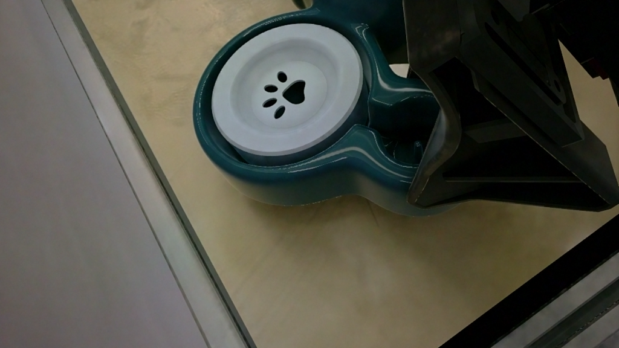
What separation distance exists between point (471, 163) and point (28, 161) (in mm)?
226

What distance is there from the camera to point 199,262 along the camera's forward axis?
0.987 ft

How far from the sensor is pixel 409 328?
234mm

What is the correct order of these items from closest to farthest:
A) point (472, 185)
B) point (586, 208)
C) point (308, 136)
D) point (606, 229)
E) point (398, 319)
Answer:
point (586, 208) → point (472, 185) → point (308, 136) → point (398, 319) → point (606, 229)

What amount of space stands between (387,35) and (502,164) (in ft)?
0.389

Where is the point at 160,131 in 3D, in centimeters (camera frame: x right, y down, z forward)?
(-11.9, -3.4, 33.7)

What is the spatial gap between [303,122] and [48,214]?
0.455 feet

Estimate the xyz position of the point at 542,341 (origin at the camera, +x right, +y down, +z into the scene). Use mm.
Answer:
(132, 94, 238)

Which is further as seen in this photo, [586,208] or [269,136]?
[269,136]

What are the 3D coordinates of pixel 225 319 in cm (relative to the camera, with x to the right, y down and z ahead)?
(-5.6, 9.6, 27.9)

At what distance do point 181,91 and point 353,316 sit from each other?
8.92 inches

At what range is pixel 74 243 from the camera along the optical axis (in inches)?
8.52

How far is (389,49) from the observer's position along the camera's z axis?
0.247 m

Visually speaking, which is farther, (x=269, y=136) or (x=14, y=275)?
(x=269, y=136)

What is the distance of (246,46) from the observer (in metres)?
0.255

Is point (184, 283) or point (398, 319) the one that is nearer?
point (398, 319)

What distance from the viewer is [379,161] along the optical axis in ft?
0.653

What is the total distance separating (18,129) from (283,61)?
0.158m

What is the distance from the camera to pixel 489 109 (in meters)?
0.110

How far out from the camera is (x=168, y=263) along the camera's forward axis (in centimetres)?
31.5

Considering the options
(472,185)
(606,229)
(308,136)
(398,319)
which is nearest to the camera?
(472,185)

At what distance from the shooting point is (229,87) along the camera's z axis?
0.245m

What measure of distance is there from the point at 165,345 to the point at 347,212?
13.1cm
